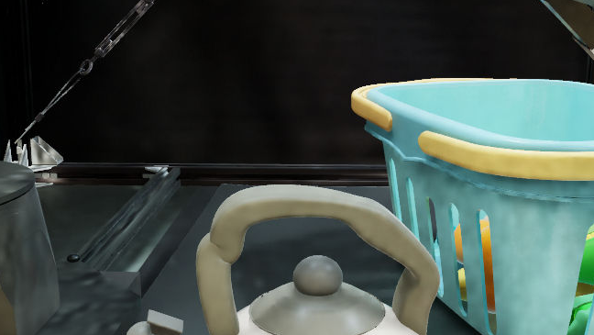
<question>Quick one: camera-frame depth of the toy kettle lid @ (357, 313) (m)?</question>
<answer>about 0.302 metres</answer>
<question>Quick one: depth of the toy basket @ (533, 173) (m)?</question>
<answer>about 0.349 metres</answer>
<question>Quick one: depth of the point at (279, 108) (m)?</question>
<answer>about 0.798 metres</answer>
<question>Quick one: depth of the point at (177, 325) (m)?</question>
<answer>about 0.310 metres</answer>
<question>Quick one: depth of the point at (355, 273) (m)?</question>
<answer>about 0.548 metres</answer>
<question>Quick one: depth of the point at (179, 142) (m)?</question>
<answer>about 0.813 metres</answer>
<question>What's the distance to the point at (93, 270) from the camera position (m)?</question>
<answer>about 0.463 metres</answer>
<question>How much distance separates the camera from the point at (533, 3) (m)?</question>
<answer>about 0.758 metres</answer>
